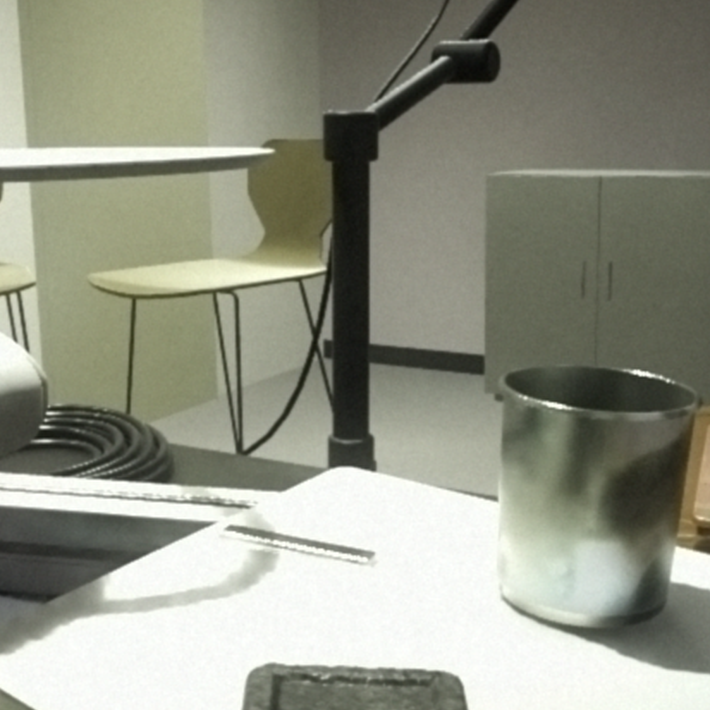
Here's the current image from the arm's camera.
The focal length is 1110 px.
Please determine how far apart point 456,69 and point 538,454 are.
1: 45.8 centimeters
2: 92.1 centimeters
1: 45.8 centimeters
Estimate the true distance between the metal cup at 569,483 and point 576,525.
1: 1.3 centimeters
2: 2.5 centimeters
1: 1.3 centimeters
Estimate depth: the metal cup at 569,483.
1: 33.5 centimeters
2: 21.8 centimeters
1: 33.5 centimeters
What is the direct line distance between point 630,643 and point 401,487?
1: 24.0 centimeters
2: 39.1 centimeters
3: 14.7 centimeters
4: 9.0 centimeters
3: 14.7 centimeters
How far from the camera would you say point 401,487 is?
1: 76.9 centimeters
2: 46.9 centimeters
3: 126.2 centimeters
2: 46.9 centimeters
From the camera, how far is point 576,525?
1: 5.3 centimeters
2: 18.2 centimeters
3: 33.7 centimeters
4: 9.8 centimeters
3: 33.7 centimeters
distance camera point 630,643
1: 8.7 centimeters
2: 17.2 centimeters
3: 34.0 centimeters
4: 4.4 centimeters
3: 34.0 centimeters
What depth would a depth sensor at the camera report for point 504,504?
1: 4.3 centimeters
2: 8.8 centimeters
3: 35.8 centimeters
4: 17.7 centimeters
3: 35.8 centimeters
